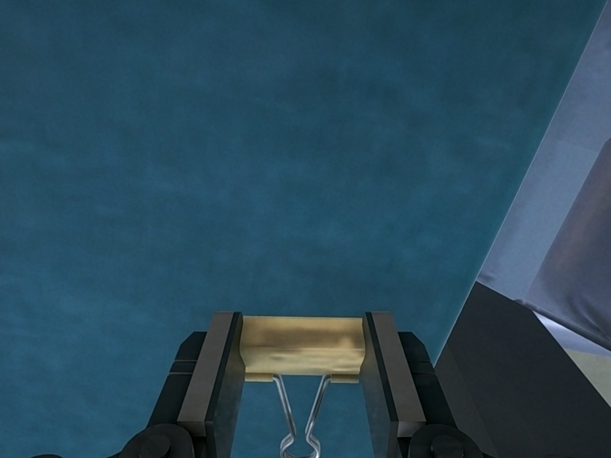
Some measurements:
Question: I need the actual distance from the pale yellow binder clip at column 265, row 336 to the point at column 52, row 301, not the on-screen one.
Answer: 0.111 m

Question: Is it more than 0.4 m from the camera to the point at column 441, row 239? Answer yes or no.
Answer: No

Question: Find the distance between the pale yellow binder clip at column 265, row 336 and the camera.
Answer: 0.111 m

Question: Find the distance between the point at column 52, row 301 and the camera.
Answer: 0.172 m

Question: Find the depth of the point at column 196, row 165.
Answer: 0.148 m

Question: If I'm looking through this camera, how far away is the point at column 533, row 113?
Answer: 0.141 m

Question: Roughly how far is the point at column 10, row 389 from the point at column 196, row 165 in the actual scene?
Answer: 0.142 m

